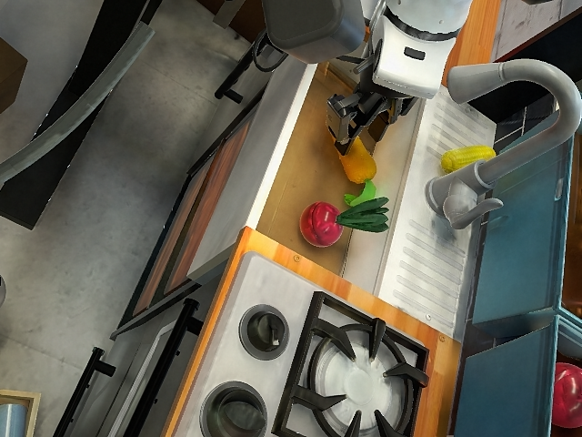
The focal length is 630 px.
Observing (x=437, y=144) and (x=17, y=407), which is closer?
(x=437, y=144)

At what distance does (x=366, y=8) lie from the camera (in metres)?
0.670

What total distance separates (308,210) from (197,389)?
10.65 inches

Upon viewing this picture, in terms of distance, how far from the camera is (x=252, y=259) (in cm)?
58.6

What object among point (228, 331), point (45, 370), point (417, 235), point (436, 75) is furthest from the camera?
point (45, 370)

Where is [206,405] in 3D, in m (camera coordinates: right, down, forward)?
(-0.069, 0.153, 0.517)

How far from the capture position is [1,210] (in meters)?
1.030

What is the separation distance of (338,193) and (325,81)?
0.518ft

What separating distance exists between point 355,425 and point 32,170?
766 millimetres

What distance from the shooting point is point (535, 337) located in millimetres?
551

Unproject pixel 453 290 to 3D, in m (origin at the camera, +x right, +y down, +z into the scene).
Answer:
(0.184, 0.082, 0.717)

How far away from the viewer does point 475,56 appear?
0.882m

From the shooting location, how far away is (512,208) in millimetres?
677

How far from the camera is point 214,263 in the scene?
684mm

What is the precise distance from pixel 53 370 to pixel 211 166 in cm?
41.2

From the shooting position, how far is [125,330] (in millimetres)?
990

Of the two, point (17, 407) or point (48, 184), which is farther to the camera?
point (48, 184)
